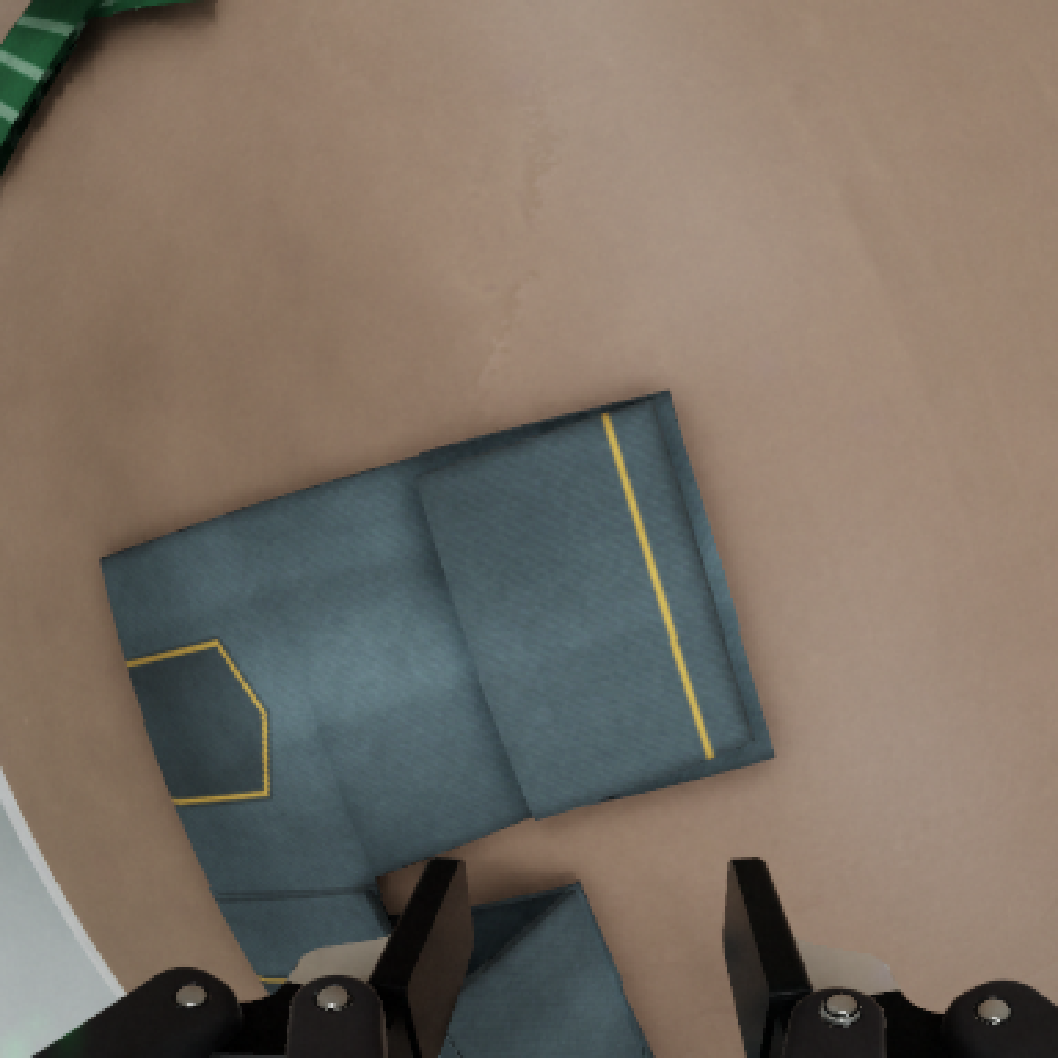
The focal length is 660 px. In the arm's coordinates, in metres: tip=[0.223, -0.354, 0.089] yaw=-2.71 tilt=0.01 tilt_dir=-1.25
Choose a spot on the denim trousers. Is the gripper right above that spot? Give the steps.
Denim trousers: at (287, 745)
Going straight down, the gripper lands at: (607, 718)
Gap right in the picture ≈ -0.121 m
Gap up in the picture ≈ -0.019 m
Picture right, in the arm's axes = (cos(yaw), sin(yaw)) = (cos(-2.71), sin(-2.71)) = (-0.908, -0.418)
Picture up, in the arm's axes = (-sin(yaw), cos(yaw)) = (0.418, -0.908)
Move = gap right · picture right + gap up · picture up = -0.121 · (-0.908, -0.418) + (-0.019) · (0.418, -0.908) = (0.102, 0.068) m
Target = tip + move = (0.223, -0.354) + (0.102, 0.068) = (0.325, -0.286) m
Distance to move = √(0.102² + 0.068²) = 0.123 m
Lined up (within 0.02 m)? 0.123 ≥ 0.02, so no
